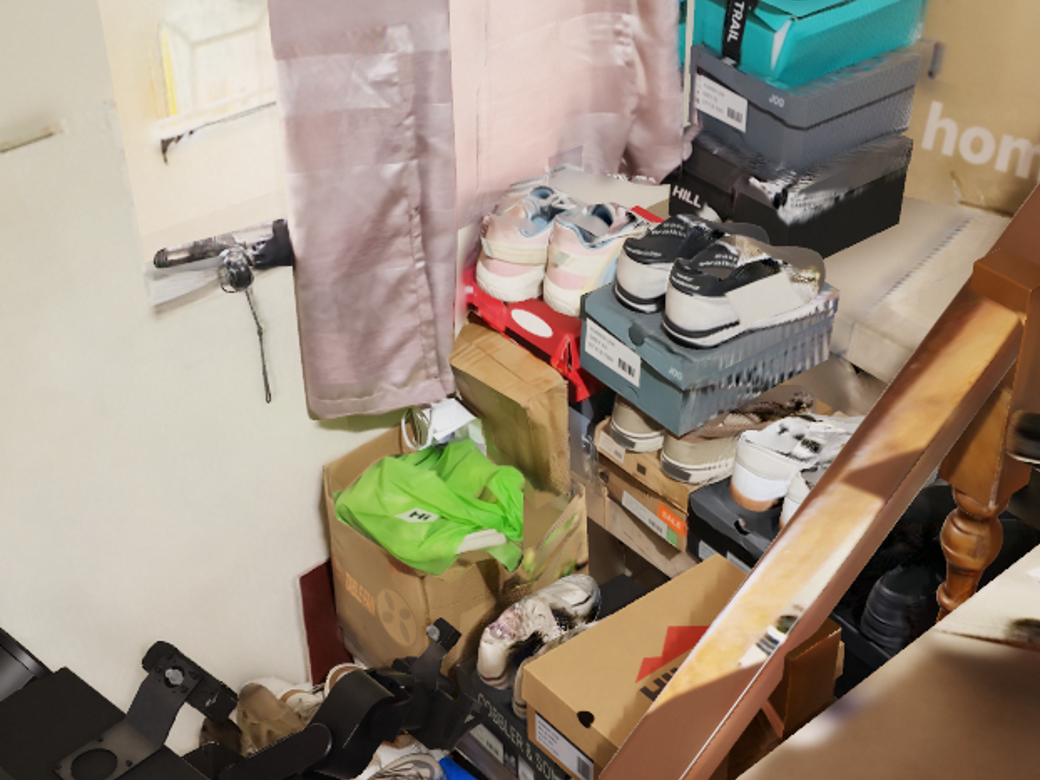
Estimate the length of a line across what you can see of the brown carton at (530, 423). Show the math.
True span ≈ 25.6 cm
Edges: (481, 318), (563, 493)
Apparent span = sqrt((563 - 481)^2 + (493 - 318)^2) = 193 px
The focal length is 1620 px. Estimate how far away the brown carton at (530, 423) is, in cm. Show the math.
Distance from the camera = focal length * true span / apparent span = 1620 * 25.6 / 193 = 214.9 cm
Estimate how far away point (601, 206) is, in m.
2.120
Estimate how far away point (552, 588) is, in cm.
213.8
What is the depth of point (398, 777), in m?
2.144
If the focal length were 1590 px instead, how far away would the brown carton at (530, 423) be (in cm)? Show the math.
Distance from the camera = focal length * true span / apparent span = 1590 * 25.6 / 193 = 210.9 cm
